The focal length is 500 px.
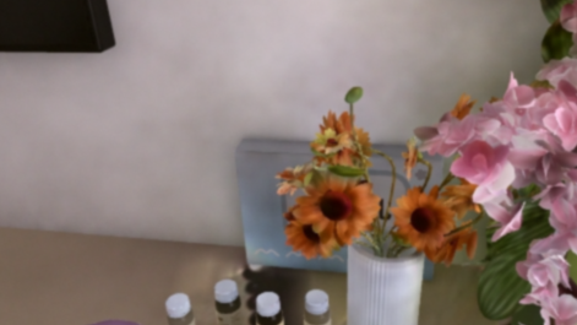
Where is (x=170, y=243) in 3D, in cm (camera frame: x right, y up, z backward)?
(-23.8, -16.4, -101.5)

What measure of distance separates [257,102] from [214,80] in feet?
0.265

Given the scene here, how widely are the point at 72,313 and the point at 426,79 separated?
70.0 centimetres

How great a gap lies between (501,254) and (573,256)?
0.449 ft

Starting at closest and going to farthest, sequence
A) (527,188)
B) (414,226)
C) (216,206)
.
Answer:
(414,226)
(527,188)
(216,206)

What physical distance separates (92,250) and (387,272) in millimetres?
652

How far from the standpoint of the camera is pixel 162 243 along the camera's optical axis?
101.7cm

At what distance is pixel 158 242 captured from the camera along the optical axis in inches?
40.22

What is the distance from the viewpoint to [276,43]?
0.787 meters

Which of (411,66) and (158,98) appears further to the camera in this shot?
(158,98)

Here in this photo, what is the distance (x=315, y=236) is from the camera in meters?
0.591

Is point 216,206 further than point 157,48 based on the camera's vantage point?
Yes

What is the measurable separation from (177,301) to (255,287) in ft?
0.651

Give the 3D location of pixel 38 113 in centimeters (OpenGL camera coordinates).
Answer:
(-47.0, 9.2, -95.0)

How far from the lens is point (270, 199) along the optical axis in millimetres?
861

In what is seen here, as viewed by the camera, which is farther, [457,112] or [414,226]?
[414,226]

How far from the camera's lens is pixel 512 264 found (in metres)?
0.534

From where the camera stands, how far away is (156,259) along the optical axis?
0.971 m

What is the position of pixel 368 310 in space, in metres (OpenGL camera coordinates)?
(0.106, -0.197, -0.656)

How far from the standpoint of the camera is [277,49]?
31.14 inches

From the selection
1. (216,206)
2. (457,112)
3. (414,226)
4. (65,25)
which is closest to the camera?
(457,112)

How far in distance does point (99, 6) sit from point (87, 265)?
1.589 ft

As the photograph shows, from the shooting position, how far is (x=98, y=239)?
1043 mm
